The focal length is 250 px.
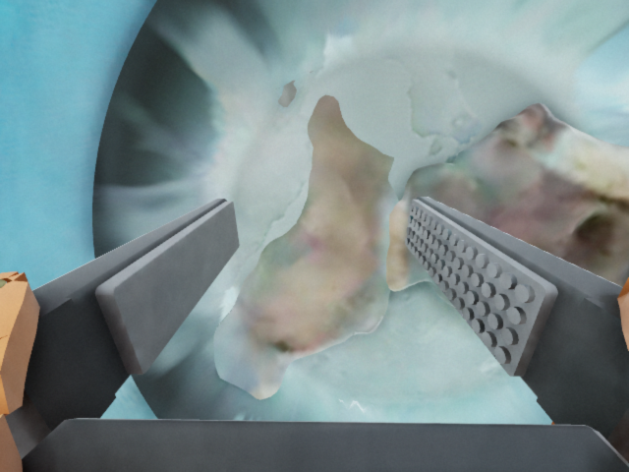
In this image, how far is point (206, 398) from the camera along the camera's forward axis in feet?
0.419

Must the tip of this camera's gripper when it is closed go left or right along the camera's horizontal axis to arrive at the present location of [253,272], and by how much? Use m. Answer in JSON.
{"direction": "left", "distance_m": 0.043}

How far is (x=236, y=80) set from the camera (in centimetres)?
11.9

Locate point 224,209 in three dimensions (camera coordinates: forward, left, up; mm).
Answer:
(90, 33, 9)

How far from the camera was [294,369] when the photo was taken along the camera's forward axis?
17.0 cm

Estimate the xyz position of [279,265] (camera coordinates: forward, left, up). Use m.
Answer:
(0.155, 0.022, -0.019)

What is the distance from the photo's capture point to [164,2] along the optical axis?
3.17 inches

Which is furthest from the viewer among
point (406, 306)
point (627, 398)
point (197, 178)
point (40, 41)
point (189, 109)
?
point (406, 306)

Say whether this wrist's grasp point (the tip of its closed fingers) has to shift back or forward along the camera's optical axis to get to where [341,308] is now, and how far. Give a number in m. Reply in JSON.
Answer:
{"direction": "forward", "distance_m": 0.040}

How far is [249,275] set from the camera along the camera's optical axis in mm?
160

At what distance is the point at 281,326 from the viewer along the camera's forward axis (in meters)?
0.159

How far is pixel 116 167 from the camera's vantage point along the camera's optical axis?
0.097 m

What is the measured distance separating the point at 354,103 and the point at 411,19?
45mm

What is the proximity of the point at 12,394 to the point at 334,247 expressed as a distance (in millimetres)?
134

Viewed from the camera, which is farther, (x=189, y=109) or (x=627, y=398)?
(x=189, y=109)

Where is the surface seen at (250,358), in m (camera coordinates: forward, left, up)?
(0.153, 0.040, -0.076)

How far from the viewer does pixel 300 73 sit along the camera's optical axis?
0.136 m

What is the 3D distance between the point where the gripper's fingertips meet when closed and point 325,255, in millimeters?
43

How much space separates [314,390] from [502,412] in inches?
4.50

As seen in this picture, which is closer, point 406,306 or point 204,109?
point 204,109

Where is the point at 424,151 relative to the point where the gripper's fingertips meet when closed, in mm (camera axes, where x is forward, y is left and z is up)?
(25, -58, 38)

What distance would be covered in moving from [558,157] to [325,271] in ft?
0.421

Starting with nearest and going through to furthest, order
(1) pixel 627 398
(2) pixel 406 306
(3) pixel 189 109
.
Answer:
(1) pixel 627 398 < (3) pixel 189 109 < (2) pixel 406 306

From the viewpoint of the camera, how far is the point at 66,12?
71 millimetres

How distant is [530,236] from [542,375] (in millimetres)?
112

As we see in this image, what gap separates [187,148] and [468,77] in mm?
149

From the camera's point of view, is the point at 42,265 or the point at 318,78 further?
the point at 318,78
